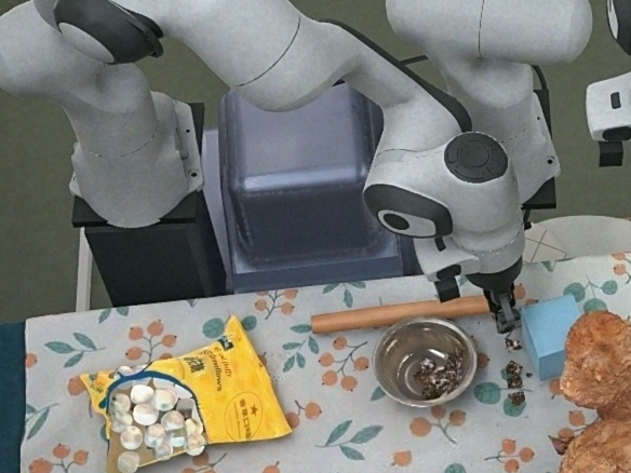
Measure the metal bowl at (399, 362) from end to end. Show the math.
Physical size ~ 13.5 cm
Endpoints: (371, 361), (477, 361)
Size in the image = 477 - 371 = 106 px
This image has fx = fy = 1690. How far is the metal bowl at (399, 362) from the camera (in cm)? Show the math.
Distance = focal length * physical size / size in the image = 1690 * 13.5 / 106 = 215.2 cm
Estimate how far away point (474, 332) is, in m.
2.239
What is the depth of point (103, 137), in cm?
218.8
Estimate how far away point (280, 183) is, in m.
2.349
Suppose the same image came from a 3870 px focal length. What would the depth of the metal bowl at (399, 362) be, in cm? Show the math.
Distance = focal length * physical size / size in the image = 3870 * 13.5 / 106 = 492.9 cm
